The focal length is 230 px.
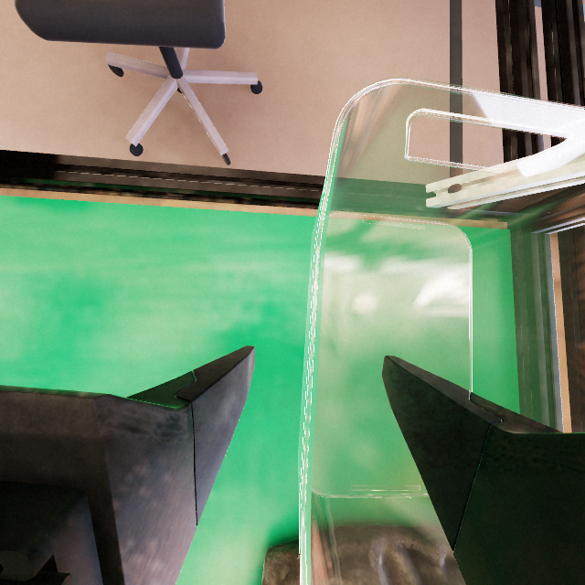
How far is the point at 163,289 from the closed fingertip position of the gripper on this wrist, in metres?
0.143

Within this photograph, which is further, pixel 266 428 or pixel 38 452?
pixel 266 428

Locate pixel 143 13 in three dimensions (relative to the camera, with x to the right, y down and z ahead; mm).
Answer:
(-356, -670, 553)

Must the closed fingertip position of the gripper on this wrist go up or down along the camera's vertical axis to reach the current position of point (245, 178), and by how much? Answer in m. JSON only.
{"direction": "up", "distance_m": 0.121}

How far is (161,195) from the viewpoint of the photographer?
18.5 cm

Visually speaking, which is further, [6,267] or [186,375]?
[6,267]

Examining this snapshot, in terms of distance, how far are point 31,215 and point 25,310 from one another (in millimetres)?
73

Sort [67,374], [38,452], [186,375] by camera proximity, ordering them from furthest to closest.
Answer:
[67,374], [186,375], [38,452]

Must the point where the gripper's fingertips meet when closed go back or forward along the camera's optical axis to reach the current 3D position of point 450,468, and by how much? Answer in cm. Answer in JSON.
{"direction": "back", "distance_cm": 4.3}

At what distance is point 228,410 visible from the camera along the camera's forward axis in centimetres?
7.4

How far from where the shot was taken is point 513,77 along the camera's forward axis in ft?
0.719

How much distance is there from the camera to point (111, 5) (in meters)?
0.543

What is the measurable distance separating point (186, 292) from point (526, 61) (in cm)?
38.1

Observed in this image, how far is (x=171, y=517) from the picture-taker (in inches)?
1.90

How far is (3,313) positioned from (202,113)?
1.083 metres

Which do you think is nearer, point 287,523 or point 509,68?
point 287,523

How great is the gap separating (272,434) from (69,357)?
0.538ft

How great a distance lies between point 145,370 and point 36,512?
0.170 m

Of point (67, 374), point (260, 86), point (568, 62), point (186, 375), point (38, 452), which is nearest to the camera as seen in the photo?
point (38, 452)

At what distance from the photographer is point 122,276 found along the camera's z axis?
180mm

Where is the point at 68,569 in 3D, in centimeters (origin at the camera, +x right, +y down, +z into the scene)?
(-3.0, 3.7, 3.1)

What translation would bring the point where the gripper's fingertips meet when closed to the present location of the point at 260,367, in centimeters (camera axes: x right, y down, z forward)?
(-3.7, 2.8, 8.2)

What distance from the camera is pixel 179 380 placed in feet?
0.205

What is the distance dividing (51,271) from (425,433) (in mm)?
254

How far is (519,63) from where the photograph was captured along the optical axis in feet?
0.702

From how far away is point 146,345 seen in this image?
0.584 ft

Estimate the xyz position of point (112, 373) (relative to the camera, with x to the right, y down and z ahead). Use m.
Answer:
(-0.136, 0.061, 0.174)
